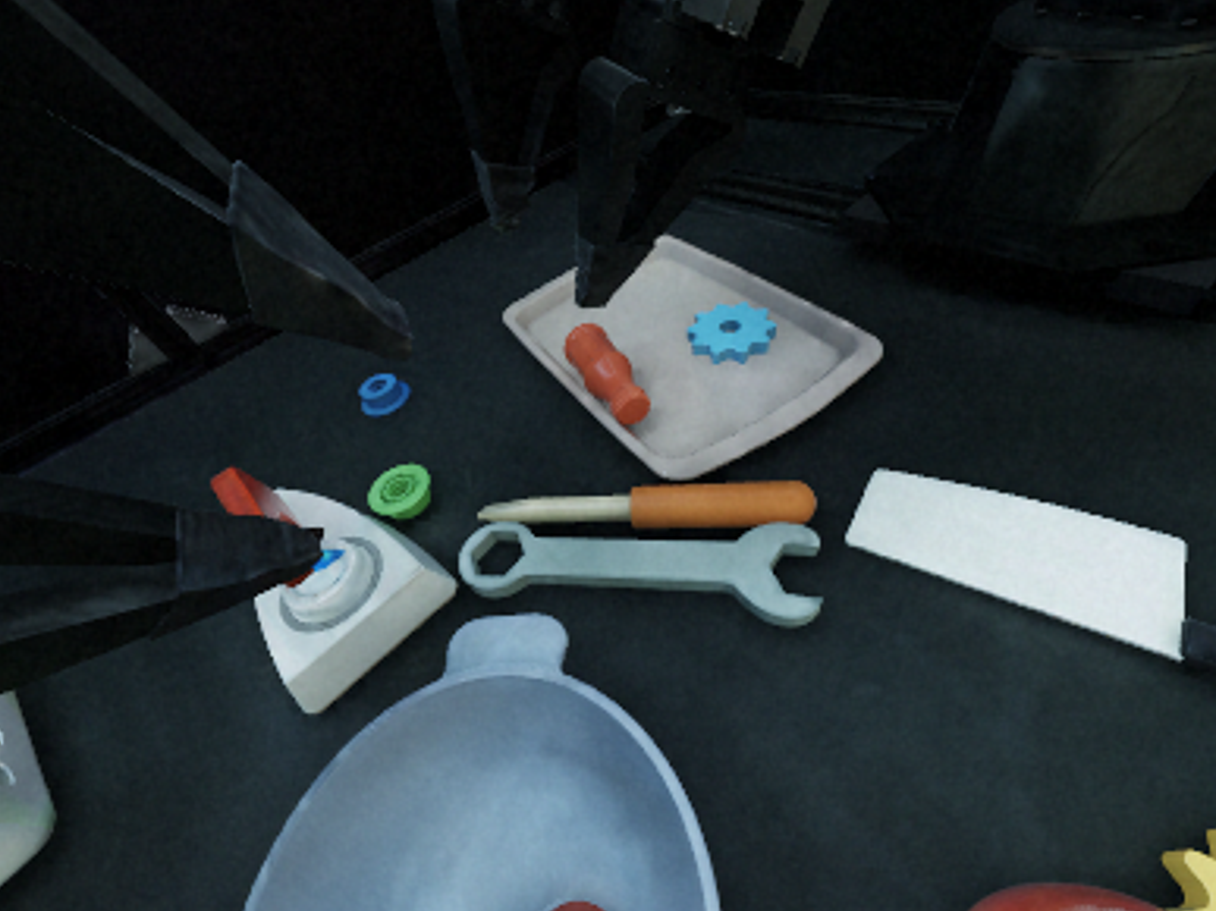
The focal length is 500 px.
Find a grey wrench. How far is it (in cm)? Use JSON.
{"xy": [730, 573], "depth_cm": 20.5}
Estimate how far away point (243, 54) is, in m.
0.352
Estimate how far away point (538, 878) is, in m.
0.160
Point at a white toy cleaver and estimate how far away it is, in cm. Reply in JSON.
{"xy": [1047, 570], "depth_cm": 18.7}
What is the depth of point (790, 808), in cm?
16.2
